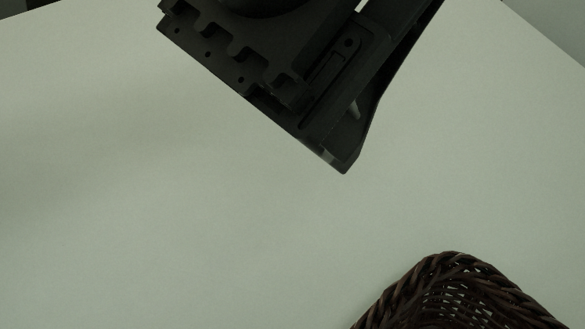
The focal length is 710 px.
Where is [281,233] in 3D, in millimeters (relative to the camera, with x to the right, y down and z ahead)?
(-9, 55, 564)

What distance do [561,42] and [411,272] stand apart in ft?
1.329

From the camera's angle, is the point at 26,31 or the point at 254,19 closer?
the point at 254,19

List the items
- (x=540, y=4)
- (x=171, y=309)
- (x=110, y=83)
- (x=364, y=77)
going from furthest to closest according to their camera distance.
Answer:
(x=540, y=4), (x=110, y=83), (x=171, y=309), (x=364, y=77)

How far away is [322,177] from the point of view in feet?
1.982

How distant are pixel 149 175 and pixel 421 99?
0.268 m

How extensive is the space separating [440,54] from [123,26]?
0.315 meters

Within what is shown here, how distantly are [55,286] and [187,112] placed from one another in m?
0.193

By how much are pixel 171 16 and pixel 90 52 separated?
1.300 ft

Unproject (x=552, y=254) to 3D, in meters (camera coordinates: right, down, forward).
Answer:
(0.215, 0.074, 0.591)

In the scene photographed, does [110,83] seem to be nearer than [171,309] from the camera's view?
No

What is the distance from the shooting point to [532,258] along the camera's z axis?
585 mm

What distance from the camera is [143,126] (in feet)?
1.998

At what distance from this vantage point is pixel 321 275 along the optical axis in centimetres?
54.6

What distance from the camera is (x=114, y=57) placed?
653 mm

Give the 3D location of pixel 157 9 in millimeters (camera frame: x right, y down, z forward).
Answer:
(-133, -152, 701)

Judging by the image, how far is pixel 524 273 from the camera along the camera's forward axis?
0.575 metres

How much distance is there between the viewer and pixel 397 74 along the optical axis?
27.37 inches

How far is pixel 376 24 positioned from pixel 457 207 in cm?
37.8

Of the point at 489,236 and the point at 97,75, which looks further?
the point at 97,75

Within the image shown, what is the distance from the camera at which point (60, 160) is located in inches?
22.62

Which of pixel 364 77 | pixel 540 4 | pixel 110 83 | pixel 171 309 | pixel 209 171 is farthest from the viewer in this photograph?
pixel 540 4

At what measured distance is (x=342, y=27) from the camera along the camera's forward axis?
26.3 centimetres
